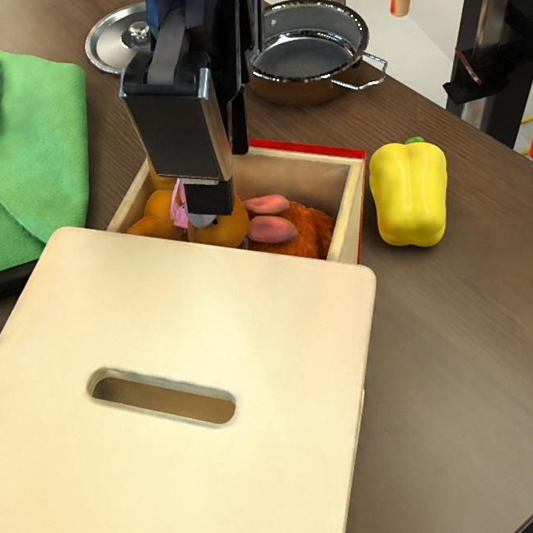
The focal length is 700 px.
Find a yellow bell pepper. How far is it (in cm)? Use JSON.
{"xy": [420, 183], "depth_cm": 40.4}
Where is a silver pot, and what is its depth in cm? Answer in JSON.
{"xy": [314, 37], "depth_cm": 56.6}
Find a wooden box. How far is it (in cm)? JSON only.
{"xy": [163, 313], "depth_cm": 29.1}
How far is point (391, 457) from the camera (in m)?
0.347
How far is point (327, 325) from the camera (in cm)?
27.5
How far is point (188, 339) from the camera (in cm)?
28.1
